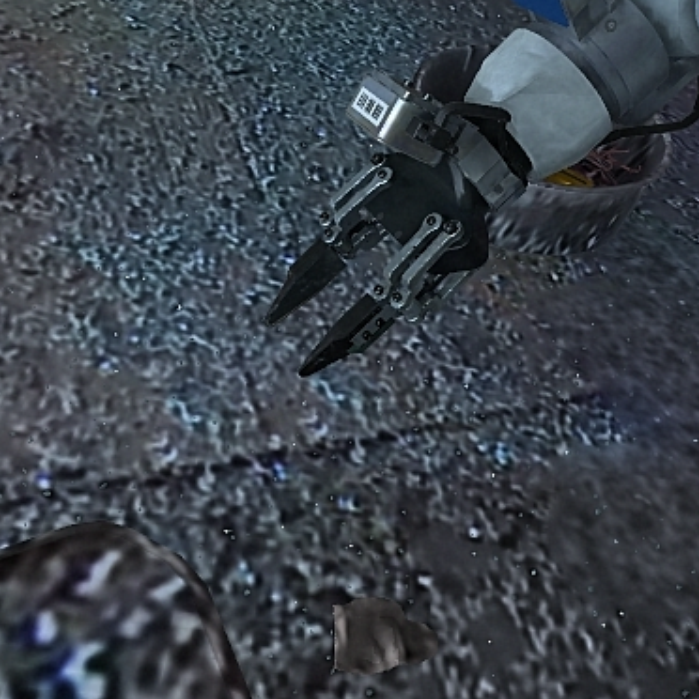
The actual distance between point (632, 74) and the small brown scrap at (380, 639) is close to 32.4 cm.
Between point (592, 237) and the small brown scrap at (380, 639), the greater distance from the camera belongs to point (592, 237).
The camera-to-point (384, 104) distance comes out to 39.3 cm.
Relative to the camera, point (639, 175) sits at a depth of 73.9 cm.
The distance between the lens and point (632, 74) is 41.6 cm.
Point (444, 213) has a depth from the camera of 43.5 cm.
